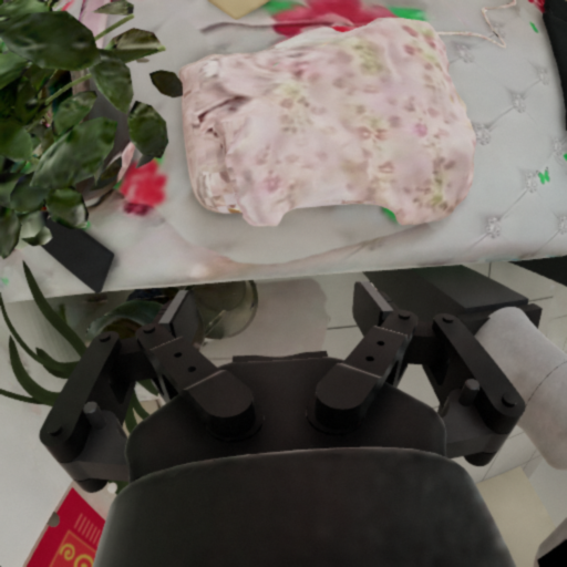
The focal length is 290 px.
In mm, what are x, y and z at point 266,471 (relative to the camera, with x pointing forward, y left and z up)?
(27, 2, -21)

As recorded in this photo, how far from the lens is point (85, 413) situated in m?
0.06

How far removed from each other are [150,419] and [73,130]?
10.4 cm

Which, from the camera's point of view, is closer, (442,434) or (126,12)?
(442,434)

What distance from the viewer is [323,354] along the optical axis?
0.09 meters

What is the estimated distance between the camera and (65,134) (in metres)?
0.07

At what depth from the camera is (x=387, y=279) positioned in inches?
30.35

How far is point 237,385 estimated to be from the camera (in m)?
0.07

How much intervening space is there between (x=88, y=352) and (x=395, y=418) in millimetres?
104

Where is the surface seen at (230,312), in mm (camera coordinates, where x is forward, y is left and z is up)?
(1195, 223, -125)

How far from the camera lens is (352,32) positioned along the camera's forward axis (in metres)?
0.21

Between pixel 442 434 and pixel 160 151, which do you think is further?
pixel 160 151

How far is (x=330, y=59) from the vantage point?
0.22 m

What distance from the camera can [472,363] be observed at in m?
0.07

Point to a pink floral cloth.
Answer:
(391, 98)

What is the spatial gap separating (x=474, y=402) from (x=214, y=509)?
8.0cm

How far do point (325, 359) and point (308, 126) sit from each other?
9.24 inches

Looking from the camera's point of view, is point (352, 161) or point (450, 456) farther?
point (352, 161)
